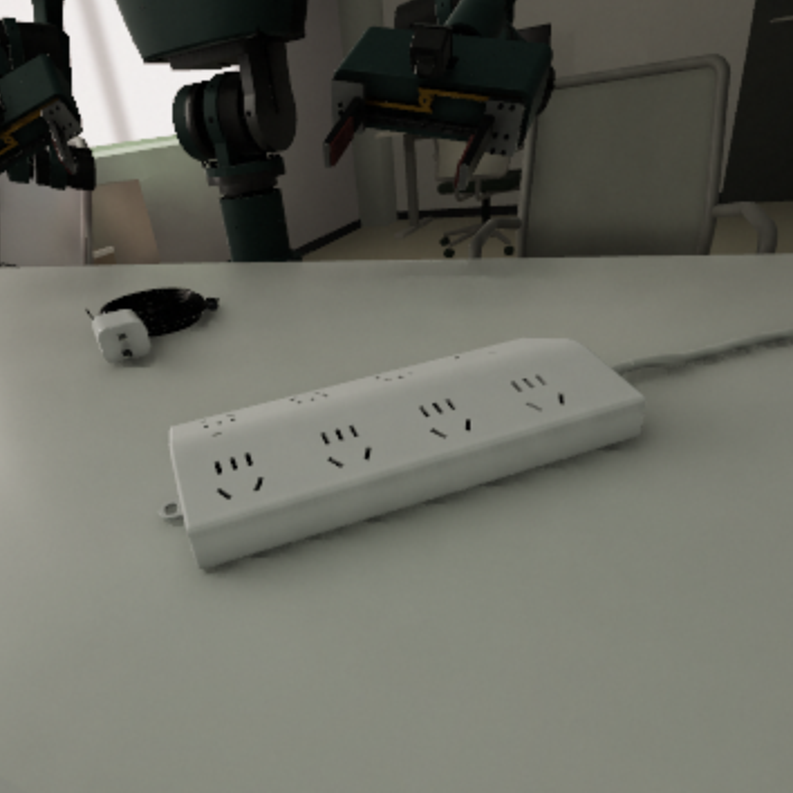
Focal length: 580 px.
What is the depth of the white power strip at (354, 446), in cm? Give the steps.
Real size ≈ 21.3 cm
Edge pixels: (163, 505), (611, 368)
Size in the image = √((611 − 163)² + (505 − 368)²) = 468 px
Depth = focal length × real size ÷ size in the image = 580 × 21.3 ÷ 468 = 26.4 cm
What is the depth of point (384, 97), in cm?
44.9
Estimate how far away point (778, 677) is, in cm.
15.6
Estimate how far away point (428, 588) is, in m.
0.202
